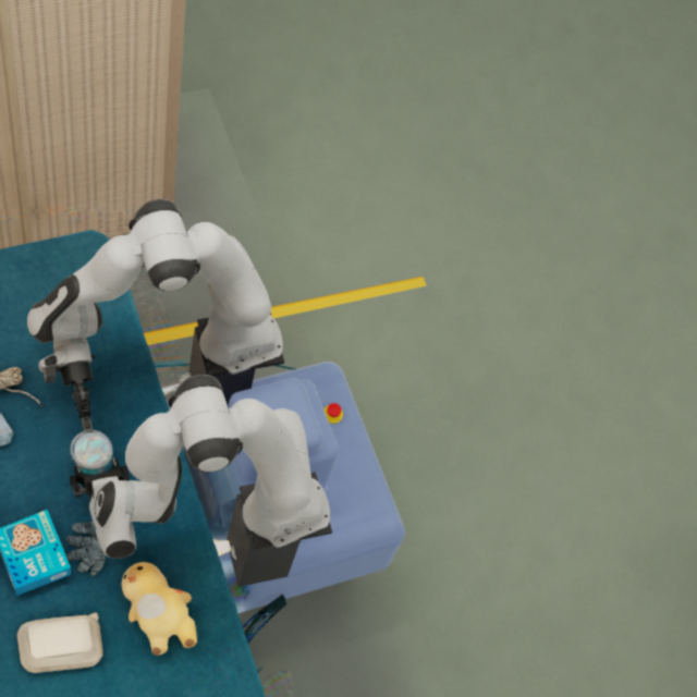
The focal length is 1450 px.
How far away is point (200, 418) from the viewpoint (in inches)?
122.37

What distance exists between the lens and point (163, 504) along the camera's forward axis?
3.402 metres

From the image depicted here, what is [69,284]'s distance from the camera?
3417mm

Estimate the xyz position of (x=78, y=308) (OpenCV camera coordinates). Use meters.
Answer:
(-0.664, -0.098, 3.570)

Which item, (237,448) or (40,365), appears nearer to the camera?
(237,448)

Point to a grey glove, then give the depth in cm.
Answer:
(88, 546), 359.5 cm

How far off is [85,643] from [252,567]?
571mm

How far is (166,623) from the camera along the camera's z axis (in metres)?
3.445

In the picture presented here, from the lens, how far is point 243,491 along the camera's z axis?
3.726m

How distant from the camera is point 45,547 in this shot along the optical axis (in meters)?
3.529

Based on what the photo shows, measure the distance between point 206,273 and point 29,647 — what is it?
0.970m

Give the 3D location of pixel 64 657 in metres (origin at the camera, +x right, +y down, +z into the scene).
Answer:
(-0.668, 0.727, 3.415)

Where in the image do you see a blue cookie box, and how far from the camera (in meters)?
(23, 546), 3.522 meters

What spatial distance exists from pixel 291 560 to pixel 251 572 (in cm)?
11.2

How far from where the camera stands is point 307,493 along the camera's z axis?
11.029ft

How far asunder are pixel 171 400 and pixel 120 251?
386 millimetres

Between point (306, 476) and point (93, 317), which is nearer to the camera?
point (306, 476)

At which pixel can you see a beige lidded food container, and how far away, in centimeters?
(78, 646), 341.7 centimeters

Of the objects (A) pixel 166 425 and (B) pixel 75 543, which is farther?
(B) pixel 75 543

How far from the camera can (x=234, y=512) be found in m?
3.817

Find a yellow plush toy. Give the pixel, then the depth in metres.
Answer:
[163, 619], 3.439 metres
